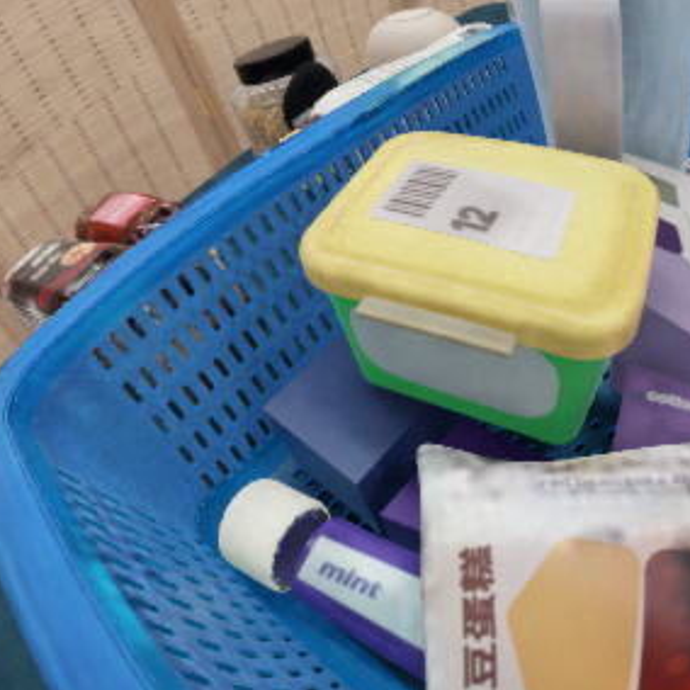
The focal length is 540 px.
By my estimate, the yellow lidded tub at (x=440, y=314) is 120 mm from the camera.
The distance from the camera to the white snack packet at (x=620, y=611) is 98 mm.
Of the pale blue mug at (x=625, y=91) and pixel (x=224, y=98), the more distant from the viewpoint is pixel (x=224, y=98).
Depth-wise, of pixel (x=508, y=234) and pixel (x=168, y=71), the nearer is pixel (x=508, y=234).
The distance of the yellow lidded tub at (x=440, y=314) from the pale blue mug at (x=625, y=91) is about 127 mm.
